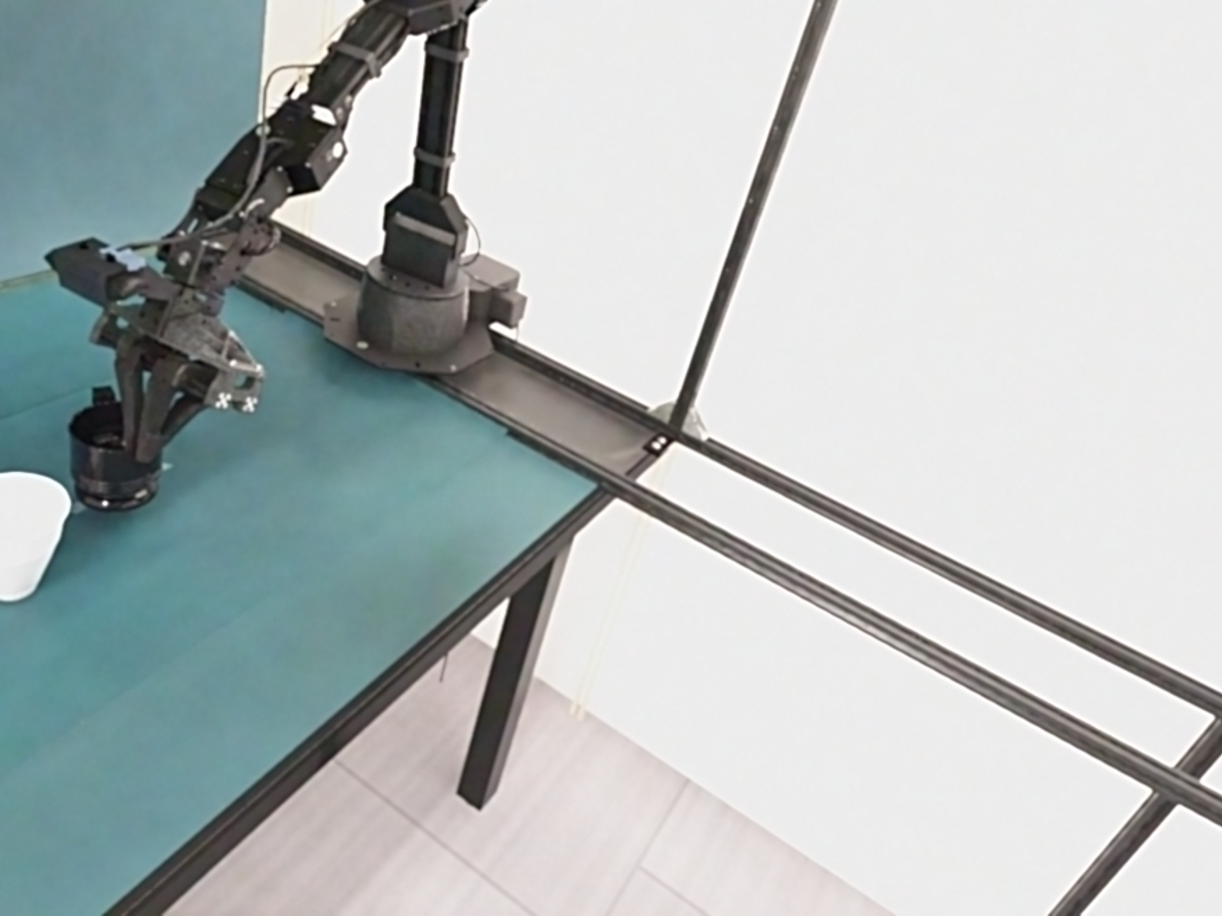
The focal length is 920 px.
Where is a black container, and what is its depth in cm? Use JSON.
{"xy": [100, 460], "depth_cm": 73.6}
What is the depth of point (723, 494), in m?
1.35
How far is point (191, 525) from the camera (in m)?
0.81
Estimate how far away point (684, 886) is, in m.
1.42
